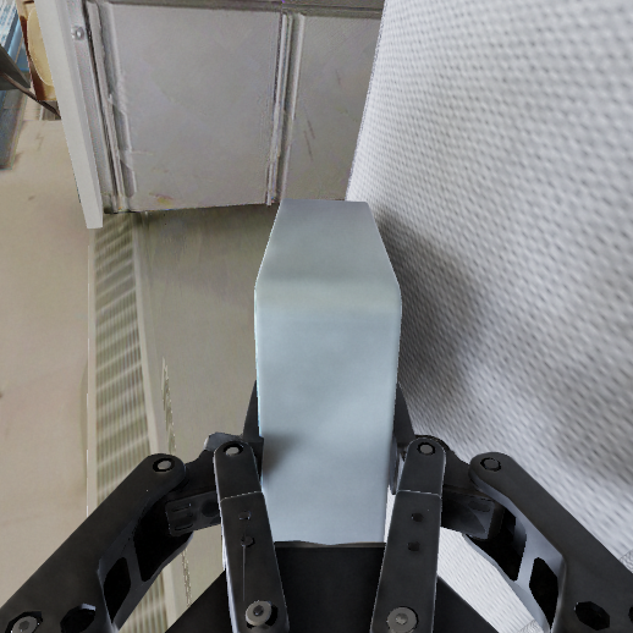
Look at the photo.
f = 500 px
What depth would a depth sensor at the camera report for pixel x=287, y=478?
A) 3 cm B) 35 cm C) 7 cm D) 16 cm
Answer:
D) 16 cm
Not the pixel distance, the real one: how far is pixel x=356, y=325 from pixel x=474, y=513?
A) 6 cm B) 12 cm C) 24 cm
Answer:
A) 6 cm
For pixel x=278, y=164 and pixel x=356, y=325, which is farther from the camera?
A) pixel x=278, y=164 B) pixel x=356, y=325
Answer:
A) pixel x=278, y=164
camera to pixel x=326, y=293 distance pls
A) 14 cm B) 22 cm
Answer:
A) 14 cm
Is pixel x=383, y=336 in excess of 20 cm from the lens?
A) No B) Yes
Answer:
A) No
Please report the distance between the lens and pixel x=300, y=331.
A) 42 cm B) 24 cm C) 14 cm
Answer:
C) 14 cm
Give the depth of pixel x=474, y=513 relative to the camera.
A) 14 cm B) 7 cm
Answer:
A) 14 cm
